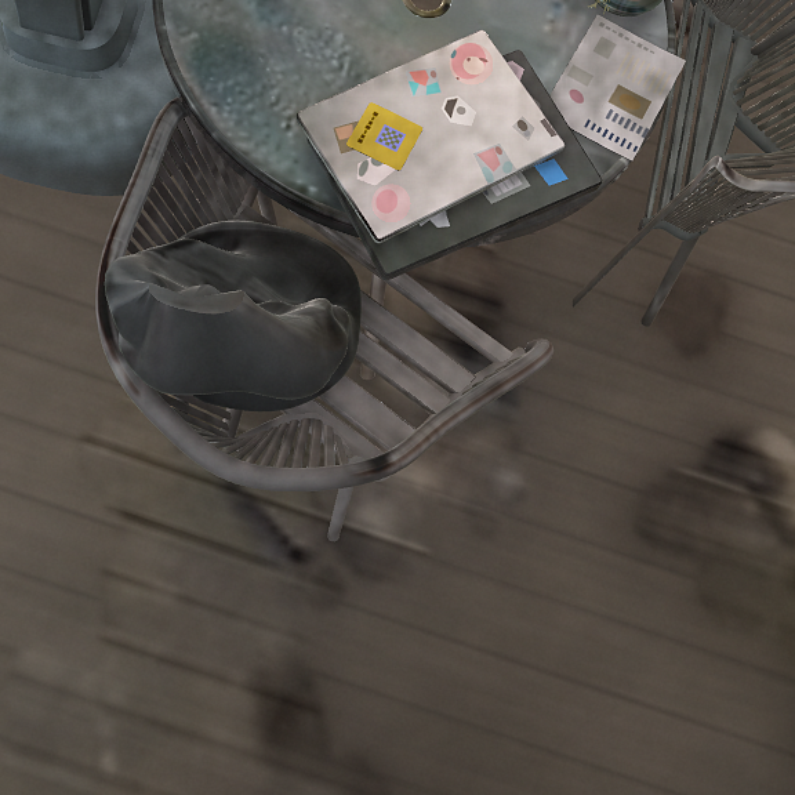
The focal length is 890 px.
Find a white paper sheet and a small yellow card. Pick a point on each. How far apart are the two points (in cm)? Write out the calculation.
White paper sheet: at (617, 106), depth ≈ 133.6 cm
Small yellow card: at (394, 140), depth ≈ 121.5 cm
Gap in the image plane ≈ 34.5 cm
Depth gap = 133.6 - 121.5 = 12.1 cm
Distance = sqrt(gap in the image plane^2 + depth gap^2) = sqrt(34.5^2 + 12.1^2) = 36.6 cm
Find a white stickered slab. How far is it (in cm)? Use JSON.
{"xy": [458, 140], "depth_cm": 122.9}
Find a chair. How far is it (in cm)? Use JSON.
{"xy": [688, 222], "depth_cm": 156.0}
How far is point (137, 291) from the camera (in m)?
1.003
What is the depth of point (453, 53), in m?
1.268
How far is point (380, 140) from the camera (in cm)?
121.2
